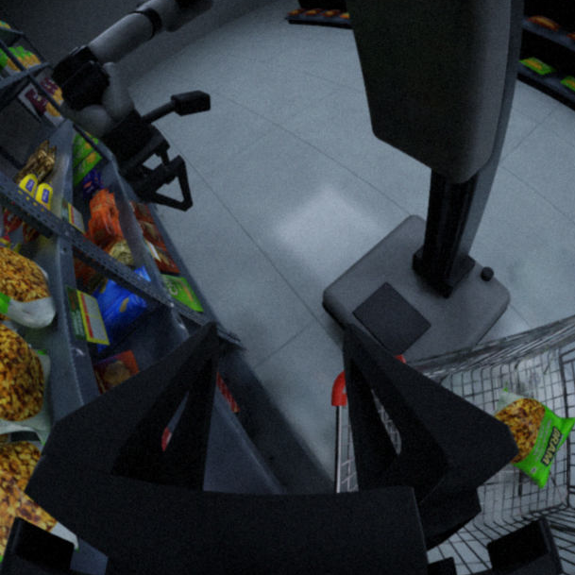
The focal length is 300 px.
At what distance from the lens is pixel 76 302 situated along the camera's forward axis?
15.04 inches

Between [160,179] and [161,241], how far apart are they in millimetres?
1274

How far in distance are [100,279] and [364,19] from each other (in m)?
0.999

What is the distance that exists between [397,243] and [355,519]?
1010 mm

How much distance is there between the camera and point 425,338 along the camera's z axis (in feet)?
2.651

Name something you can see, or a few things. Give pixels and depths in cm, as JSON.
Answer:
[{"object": "green snack bag", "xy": [528, 428], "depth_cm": 38.7}, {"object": "price card", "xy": [90, 324], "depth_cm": 38.0}, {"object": "silver wire shopping cart", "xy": [557, 325], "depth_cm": 22.9}]

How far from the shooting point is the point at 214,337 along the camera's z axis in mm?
113

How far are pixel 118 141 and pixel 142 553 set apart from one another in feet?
1.201

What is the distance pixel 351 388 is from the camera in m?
0.104

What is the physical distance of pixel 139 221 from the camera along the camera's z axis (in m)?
1.415

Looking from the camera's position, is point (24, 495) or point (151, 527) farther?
point (24, 495)

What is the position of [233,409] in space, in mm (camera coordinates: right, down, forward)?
(-189, 427, 989)

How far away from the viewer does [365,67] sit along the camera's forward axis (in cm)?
29.1

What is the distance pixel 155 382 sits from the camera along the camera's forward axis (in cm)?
6.6

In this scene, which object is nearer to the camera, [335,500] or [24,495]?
[335,500]

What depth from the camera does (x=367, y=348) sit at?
90 millimetres

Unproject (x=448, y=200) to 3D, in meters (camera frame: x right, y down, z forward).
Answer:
(0.321, -0.173, 0.525)

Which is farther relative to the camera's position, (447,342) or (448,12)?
(447,342)
